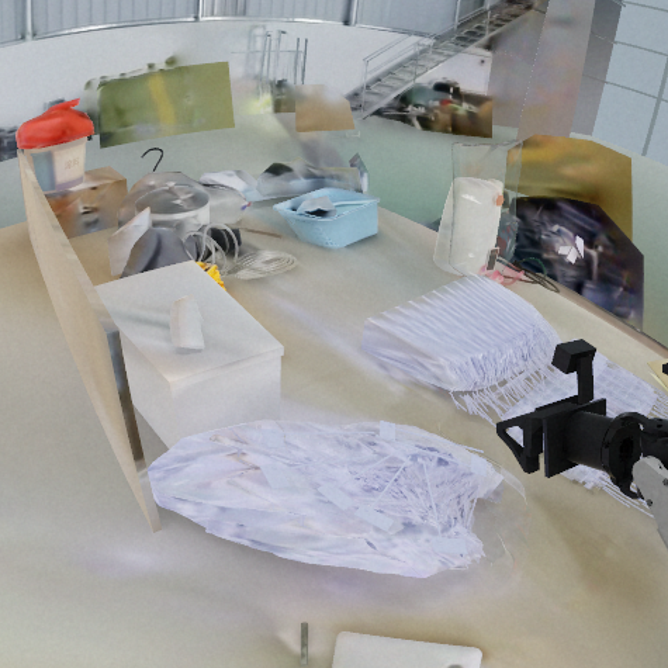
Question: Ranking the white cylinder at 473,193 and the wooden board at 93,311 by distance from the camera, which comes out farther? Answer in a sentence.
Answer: That would be the white cylinder.

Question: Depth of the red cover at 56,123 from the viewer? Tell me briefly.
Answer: Around 52.8 inches.

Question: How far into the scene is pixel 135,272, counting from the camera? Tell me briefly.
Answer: 42.1 inches.

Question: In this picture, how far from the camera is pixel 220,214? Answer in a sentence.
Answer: Pixel 220,214 sits about 60.0 inches away.

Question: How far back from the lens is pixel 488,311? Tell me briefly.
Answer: Approximately 40.8 inches.

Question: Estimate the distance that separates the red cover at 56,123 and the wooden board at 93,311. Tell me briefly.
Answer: Estimated: 45.6 inches.

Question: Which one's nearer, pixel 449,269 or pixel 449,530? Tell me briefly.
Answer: Should be pixel 449,530.

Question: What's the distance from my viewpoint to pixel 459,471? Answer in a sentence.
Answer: I'd say 25.2 inches.

